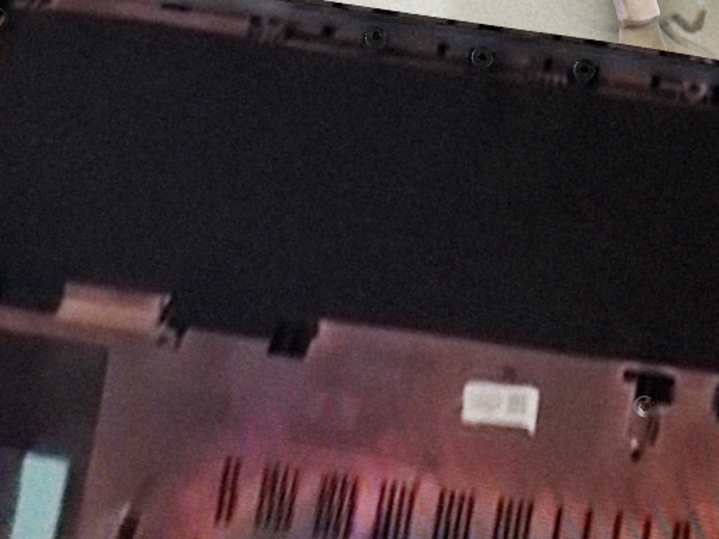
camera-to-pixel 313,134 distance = 662 mm
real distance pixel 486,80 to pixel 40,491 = 184 mm
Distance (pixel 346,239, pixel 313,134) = 33 mm
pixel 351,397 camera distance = 659 mm
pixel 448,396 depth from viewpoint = 658 mm
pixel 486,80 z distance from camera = 661 mm
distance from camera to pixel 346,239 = 660 mm
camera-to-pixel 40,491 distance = 660 mm
